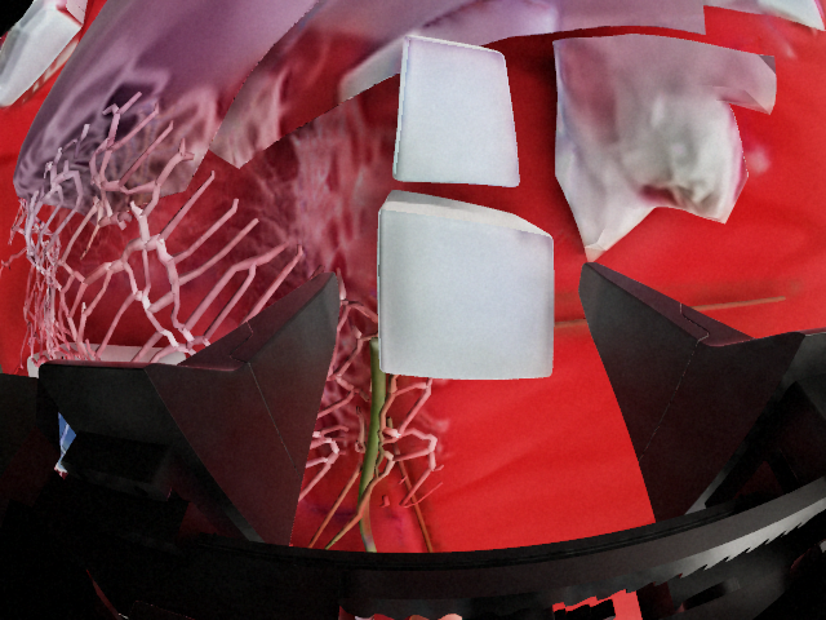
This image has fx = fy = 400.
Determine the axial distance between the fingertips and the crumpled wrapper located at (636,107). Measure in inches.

0.7 in

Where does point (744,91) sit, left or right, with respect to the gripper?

Right

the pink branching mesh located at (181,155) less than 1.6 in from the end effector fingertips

No

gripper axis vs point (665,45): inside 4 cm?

No

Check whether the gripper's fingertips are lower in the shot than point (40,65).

Yes

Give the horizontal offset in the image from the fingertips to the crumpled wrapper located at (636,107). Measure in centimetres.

5.4 cm to the right

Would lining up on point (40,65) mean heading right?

No

